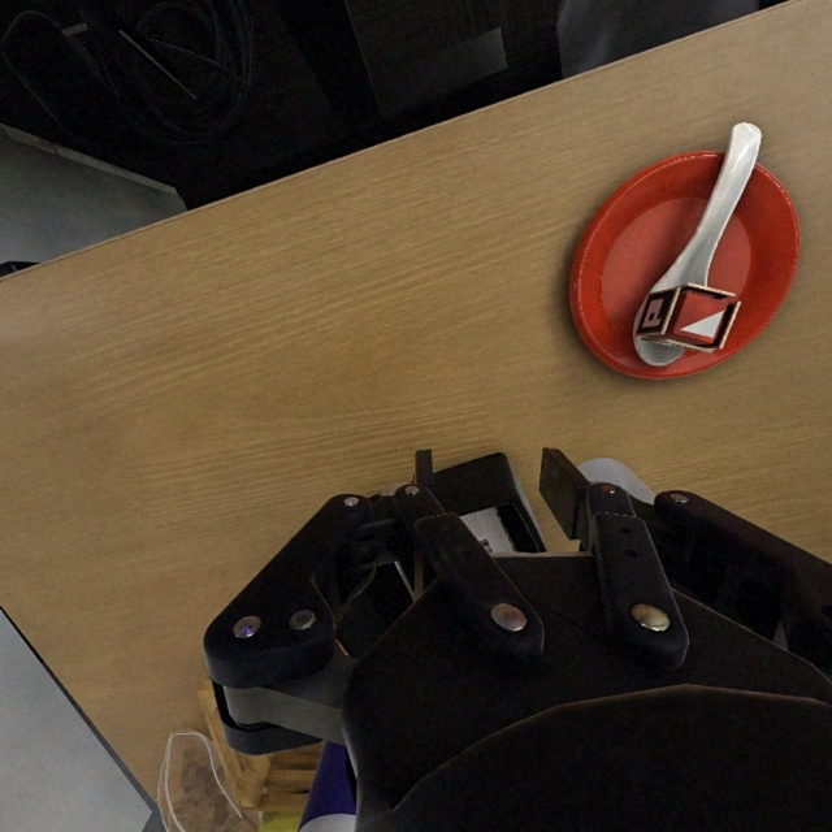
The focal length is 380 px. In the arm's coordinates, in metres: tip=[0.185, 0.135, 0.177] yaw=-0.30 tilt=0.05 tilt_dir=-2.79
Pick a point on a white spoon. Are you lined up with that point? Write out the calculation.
White spoon: pixel (685, 268)
Where the gripper would land: (465, 392)
Offset right in the image ≈ 0.136 m
Offset up in the image ≈ 0.085 m
Image right, in the arm's axes = (cos(yaw), sin(yaw)) = (cos(-0.30), sin(-0.30)) = (0.955, -0.296)
Image up, in the arm's axes = (-sin(yaw), cos(yaw)) = (0.296, 0.955)
Move = offset right × image right + offset up × image up = 0.136 × (0.955, -0.296) + 0.085 × (0.296, 0.955) = (0.155, 0.041) m
Target = tip + move = (0.185, 0.135) + (0.155, 0.041) = (0.340, 0.176) m
Distance to move = √(0.155² + 0.041²) = 0.160 m
Lined up (within 0.02 m)? 0.160 ≥ 0.02, so no
